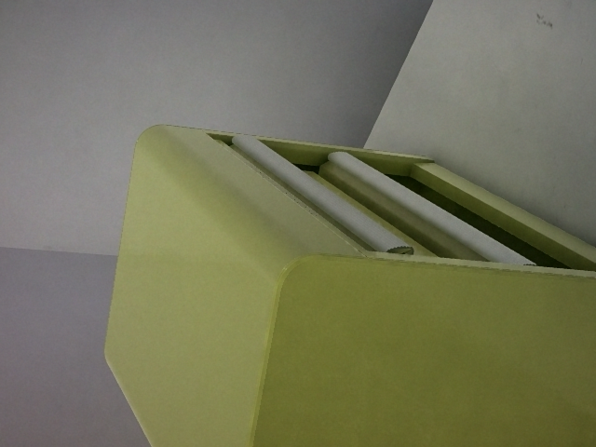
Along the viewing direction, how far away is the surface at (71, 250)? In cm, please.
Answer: Approx. 103.1 cm.
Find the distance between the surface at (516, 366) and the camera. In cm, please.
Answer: Approx. 57.9 cm.
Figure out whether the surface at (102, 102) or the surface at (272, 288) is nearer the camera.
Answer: The surface at (272, 288).
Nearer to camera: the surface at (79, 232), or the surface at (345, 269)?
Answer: The surface at (345, 269).
